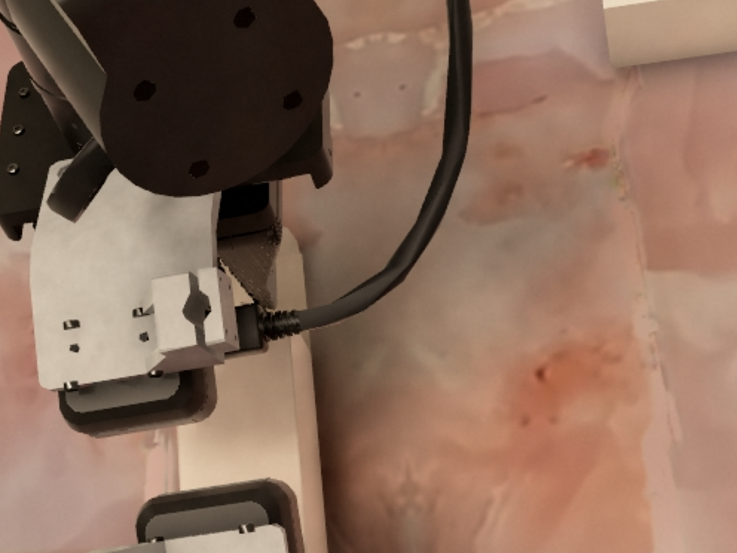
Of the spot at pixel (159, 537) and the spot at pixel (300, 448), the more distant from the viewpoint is the spot at pixel (300, 448).
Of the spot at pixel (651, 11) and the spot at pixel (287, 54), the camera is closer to the spot at pixel (287, 54).
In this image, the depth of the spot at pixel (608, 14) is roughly 53 cm.
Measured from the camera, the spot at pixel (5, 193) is 44 cm away.
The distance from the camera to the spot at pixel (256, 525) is 39 cm.
